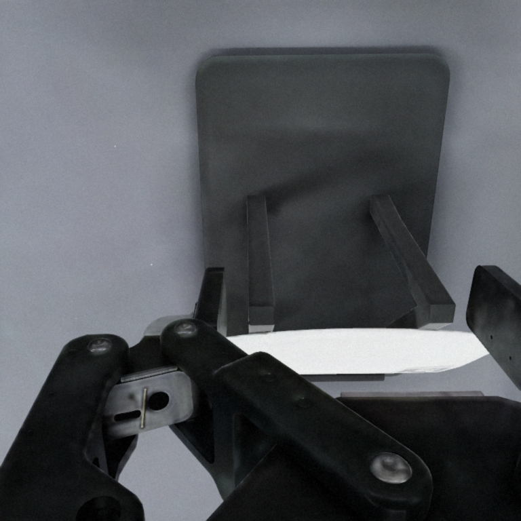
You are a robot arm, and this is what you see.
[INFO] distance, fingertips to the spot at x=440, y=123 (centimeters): 8.4
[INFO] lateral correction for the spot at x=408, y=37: right
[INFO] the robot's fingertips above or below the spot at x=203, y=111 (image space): below
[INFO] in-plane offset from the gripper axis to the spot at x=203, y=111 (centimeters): left 5.0; up 5.0
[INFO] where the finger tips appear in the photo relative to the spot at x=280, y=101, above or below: below
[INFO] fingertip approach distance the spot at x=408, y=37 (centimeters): 5.9
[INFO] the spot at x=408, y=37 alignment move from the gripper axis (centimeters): right 3.1; up 7.8
